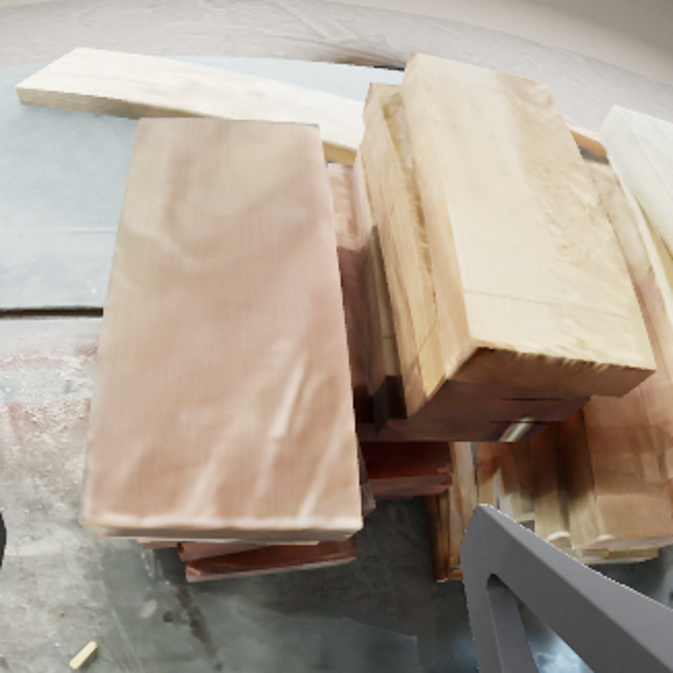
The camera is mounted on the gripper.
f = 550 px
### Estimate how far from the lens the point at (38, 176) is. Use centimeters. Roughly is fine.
51

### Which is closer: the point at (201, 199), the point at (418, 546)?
point at (201, 199)

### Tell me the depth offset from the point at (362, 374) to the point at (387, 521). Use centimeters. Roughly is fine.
13

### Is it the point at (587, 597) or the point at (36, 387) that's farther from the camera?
point at (36, 387)

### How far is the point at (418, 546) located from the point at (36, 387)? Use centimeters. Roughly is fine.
33

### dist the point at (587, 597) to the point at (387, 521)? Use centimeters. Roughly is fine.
35

